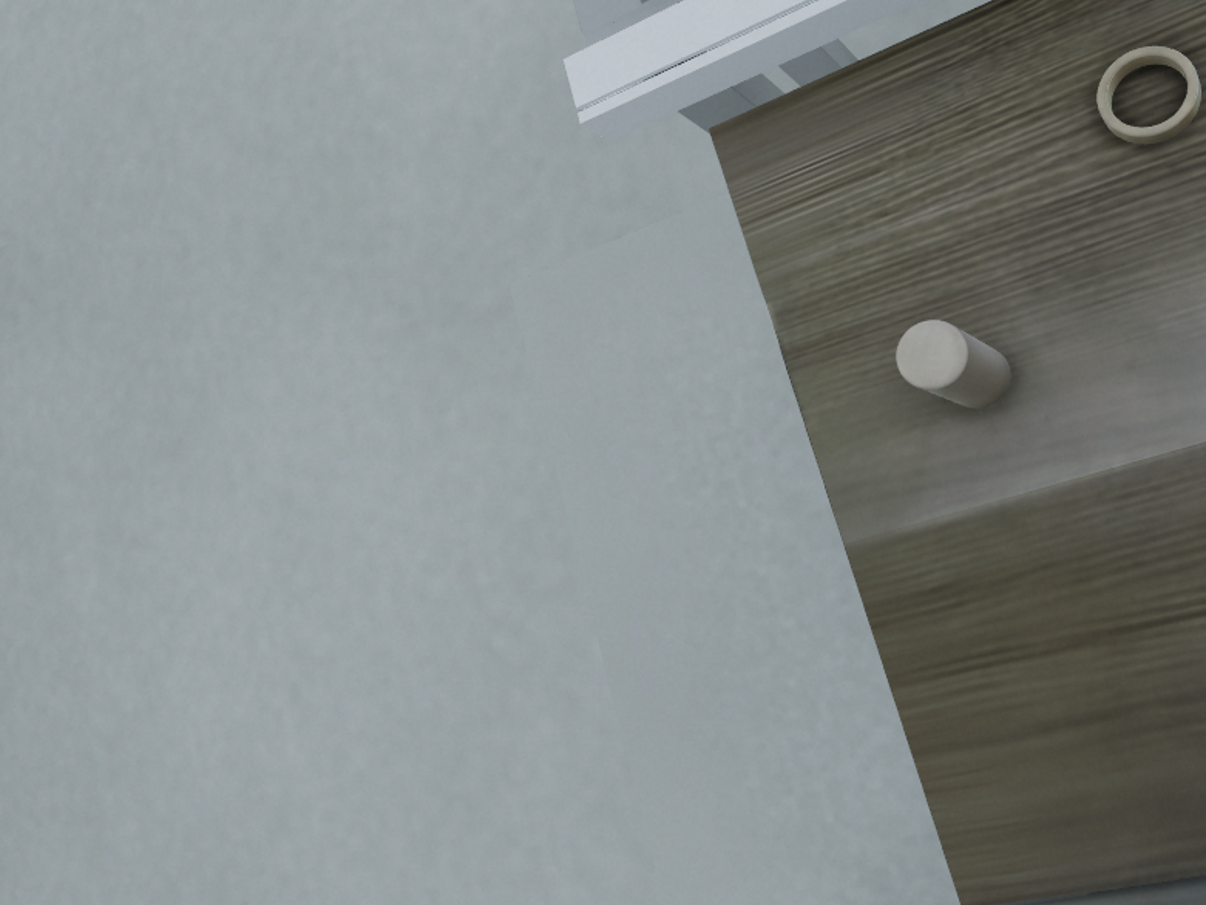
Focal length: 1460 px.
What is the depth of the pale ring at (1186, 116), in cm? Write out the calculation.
True size ≈ 4.2 cm
Edges: (1133, 49), (1163, 140)
Size in pixels = √((1163 − 1133)² + (140 − 49)²) = 96 px
Distance from the camera = focal length × true size ÷ size in pixels = 1460 × 4.2 ÷ 96 = 63.9 cm
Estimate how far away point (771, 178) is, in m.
0.745
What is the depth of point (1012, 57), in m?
0.686
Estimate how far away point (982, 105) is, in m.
0.692
